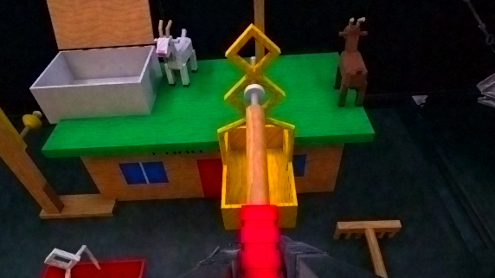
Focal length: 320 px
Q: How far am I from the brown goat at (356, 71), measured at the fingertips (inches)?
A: Approximately 10.1 in.
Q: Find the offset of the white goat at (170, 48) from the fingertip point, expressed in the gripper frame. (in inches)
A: Left by 3.4 in, up by 2.8 in, forward by 11.0 in.
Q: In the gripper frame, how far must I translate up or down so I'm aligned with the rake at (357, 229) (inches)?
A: Down by 5.2 in.
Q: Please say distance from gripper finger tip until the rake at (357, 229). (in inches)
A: Approximately 11.4 in.
